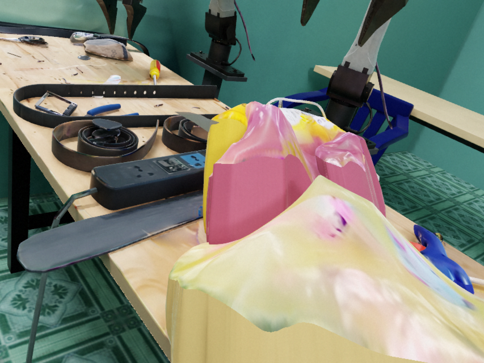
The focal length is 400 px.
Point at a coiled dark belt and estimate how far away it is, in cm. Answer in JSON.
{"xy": [108, 151], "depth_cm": 55.3}
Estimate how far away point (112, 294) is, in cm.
108.2
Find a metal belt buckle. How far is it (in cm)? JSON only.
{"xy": [74, 105], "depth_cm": 68.8}
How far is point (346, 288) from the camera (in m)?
0.279
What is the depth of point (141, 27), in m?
1.297
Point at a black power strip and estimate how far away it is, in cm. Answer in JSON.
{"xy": [180, 174], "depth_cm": 53.1}
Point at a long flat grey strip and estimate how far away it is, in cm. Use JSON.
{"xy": [112, 232], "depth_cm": 43.8}
